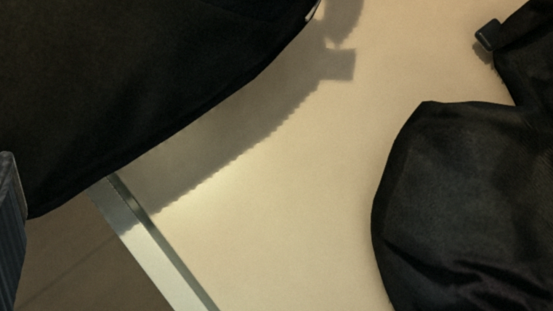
Query: What is the depth value of the spot at x=58, y=203?
Result: 47.5 cm.
Query: What is the depth value of the spot at x=235, y=206?
Result: 59.2 cm.
Query: What is the depth value of the spot at x=426, y=89?
Result: 61.1 cm.
Query: What is the depth value of the spot at x=267, y=33?
Result: 48.1 cm.
Query: What is the depth value of the spot at x=309, y=160?
Result: 59.9 cm.
Query: What is the depth value of the spot at x=368, y=307?
Result: 58.7 cm.
